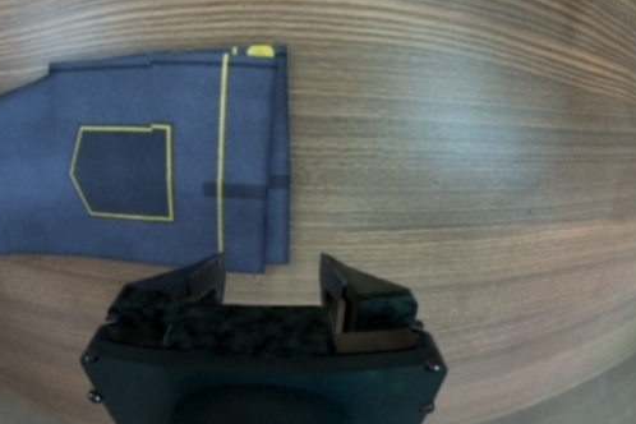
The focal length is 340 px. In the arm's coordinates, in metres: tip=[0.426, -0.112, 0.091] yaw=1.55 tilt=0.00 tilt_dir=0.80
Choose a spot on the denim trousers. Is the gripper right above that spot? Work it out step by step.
Denim trousers: pixel (138, 184)
Going straight down, the gripper lands at: (274, 225)
Offset right in the picture ≈ -0.089 m
Offset up in the picture ≈ 0.030 m
Picture right, in the arm's axes = (cos(yaw), sin(yaw)) = (cos(1.55), sin(1.55)) = (0.021, 1.000)
Picture up, in the arm's axes = (-sin(yaw), cos(yaw)) = (-1.000, 0.021)
Move = offset right × picture right + offset up × picture up = -0.089 × (0.021, 1.000) + 0.030 × (-1.000, 0.021) = (-0.032, -0.088) m
Target = tip + move = (0.426, -0.112) + (-0.032, -0.088) = (0.394, -0.200) m
Distance to move = √((-0.032)² + (-0.088)²) = 0.094 m
Lined up (within 0.02 m)? 0.094 ≥ 0.02, so no
